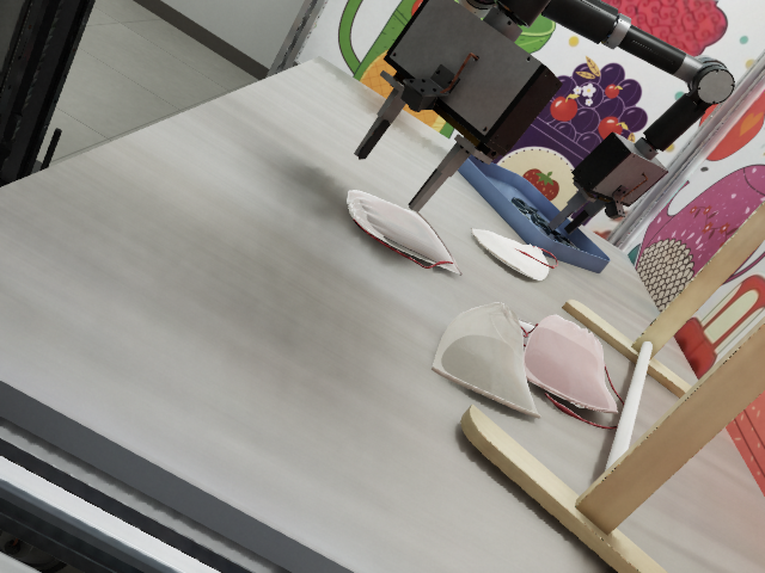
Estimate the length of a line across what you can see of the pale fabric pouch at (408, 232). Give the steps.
True size: about 13.8 cm
Edge pixels: (346, 198), (454, 258)
Size in the image = sqrt((454 - 346)^2 + (258 - 198)^2) = 124 px
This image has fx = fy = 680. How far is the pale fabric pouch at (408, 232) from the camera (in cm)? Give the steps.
Depth = focal length * true size / size in the image = 680 * 13.8 / 124 = 75.7 cm
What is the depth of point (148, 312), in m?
0.41
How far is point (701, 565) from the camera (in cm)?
52.2
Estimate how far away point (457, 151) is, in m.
0.63
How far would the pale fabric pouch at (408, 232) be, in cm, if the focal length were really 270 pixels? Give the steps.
Depth = focal length * true size / size in the image = 270 * 13.8 / 124 = 30.0 cm
